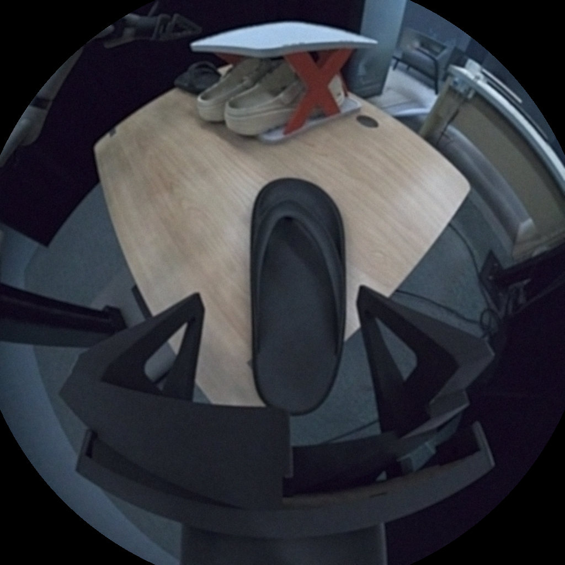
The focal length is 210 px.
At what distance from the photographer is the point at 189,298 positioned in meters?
0.102

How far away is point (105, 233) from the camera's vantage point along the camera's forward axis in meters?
1.004

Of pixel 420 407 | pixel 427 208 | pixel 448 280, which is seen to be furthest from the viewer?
pixel 448 280

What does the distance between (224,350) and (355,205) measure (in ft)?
0.835

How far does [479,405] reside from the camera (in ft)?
2.045

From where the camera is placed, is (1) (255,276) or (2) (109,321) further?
(2) (109,321)

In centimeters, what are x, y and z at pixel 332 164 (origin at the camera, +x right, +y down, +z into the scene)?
(7.8, -18.5, 29.4)

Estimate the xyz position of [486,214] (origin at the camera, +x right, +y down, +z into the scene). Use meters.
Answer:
(1.470, -0.490, 0.975)

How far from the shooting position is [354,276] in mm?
249

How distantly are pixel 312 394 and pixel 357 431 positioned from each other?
0.802m

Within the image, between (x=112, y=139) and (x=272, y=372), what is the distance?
685 mm

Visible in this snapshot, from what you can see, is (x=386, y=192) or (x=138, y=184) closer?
(x=386, y=192)

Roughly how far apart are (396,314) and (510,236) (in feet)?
6.377

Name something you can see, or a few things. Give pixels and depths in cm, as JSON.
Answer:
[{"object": "shoe rack", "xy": [276, 41], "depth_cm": 15.5}, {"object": "black flip flop", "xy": [300, 328], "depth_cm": 21.5}]

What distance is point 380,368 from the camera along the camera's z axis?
9.0 cm

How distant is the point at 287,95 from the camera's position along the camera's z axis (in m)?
0.248

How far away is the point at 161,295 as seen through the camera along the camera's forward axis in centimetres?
25.0

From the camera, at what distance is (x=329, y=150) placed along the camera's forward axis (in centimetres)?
30.2
